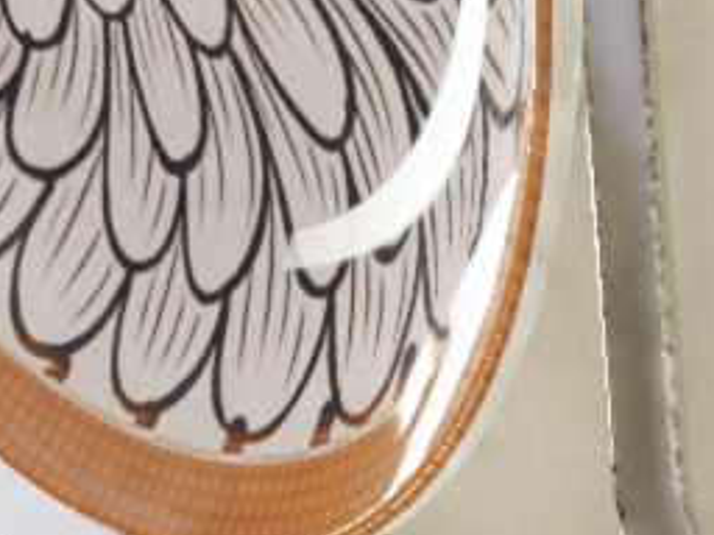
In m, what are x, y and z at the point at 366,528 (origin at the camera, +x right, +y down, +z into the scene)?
(0.001, 0.028, 0.201)

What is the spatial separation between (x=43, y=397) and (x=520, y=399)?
117 mm

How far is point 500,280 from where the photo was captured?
17.5 cm

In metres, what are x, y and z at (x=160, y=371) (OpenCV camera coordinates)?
(-0.027, 0.014, 0.256)

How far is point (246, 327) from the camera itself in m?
0.245

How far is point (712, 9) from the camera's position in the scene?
1.181ft

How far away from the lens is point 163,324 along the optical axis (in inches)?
10.17

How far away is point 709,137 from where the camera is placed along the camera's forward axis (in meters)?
0.355

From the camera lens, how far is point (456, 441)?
182 mm

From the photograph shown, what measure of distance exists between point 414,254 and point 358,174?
1.8cm

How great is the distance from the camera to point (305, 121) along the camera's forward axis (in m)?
0.231

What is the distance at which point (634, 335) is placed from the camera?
0.900 feet

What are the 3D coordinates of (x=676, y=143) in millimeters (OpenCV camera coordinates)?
(60, -23, 358)

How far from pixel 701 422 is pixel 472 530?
4.8 centimetres

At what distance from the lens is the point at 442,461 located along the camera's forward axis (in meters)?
0.185
